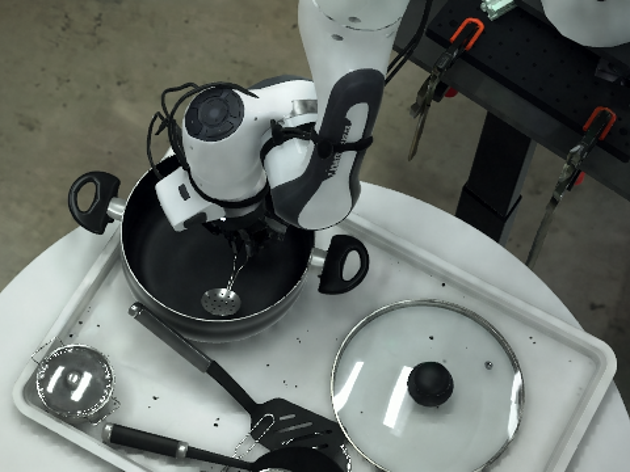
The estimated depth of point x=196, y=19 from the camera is three hundred thirty-eight centimetres.
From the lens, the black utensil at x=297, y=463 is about two hundred thirty centimetres away.
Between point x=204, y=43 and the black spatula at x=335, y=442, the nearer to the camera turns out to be the black spatula at x=335, y=442.
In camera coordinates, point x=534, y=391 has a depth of two hundred thirty-eight centimetres.
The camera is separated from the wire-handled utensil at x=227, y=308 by two hundred thirty-six centimetres.
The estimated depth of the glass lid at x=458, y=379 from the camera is two hundred thirty-four centimetres.
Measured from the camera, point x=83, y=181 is two hundred thirty-three centimetres away.
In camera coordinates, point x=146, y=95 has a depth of three hundred thirty-one centimetres.
